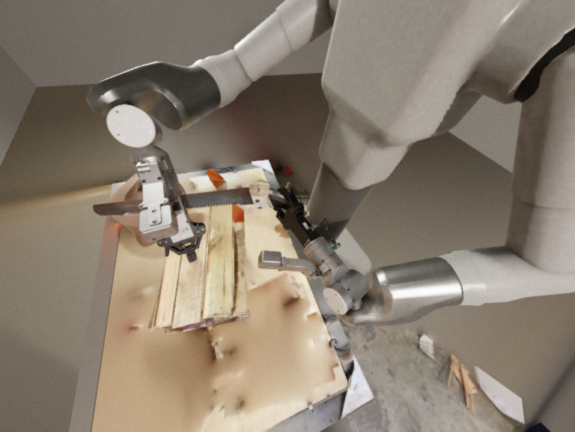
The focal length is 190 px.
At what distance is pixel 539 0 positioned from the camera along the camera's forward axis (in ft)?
0.611

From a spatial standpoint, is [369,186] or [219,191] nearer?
[219,191]

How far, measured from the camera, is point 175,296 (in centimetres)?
37.7

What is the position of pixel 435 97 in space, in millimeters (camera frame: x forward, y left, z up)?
(262, -207, 166)

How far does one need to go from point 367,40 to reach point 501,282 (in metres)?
0.436

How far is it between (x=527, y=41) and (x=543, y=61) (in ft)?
0.088

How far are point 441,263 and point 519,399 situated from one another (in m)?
1.350

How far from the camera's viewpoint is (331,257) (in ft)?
1.290

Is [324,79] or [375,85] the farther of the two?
[324,79]

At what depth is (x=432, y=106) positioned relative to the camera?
273 millimetres

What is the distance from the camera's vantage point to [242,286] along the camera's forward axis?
1.478ft

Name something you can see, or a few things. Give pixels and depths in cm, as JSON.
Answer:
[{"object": "white flat slab", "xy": [510, 400], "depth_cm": 92.9}, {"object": "wood scraps", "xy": [462, 371], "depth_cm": 96.5}, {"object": "pruning saw", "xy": [198, 199], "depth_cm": 46.3}]

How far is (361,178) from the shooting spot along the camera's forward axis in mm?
444

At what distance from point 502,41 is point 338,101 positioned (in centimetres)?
22.8

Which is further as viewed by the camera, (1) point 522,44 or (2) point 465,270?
(2) point 465,270

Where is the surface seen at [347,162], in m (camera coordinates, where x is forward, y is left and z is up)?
(0.445, -0.142, 0.127)

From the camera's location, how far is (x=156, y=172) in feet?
0.971

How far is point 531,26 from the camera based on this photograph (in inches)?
7.43
